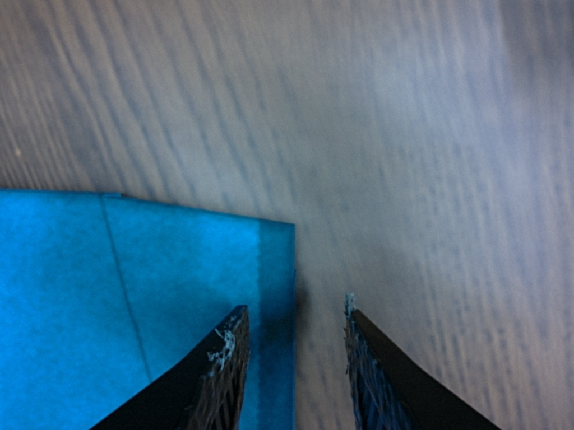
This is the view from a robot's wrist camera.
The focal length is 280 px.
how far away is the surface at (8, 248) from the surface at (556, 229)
21.8 centimetres.
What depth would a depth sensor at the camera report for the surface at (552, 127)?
11.1 centimetres.
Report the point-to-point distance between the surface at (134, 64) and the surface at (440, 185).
12.8 centimetres.
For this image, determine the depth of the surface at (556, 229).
11.5 centimetres.
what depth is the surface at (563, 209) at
11.4 centimetres.
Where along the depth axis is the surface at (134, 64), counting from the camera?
10.7 centimetres.
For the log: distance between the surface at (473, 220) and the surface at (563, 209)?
3.7 centimetres.
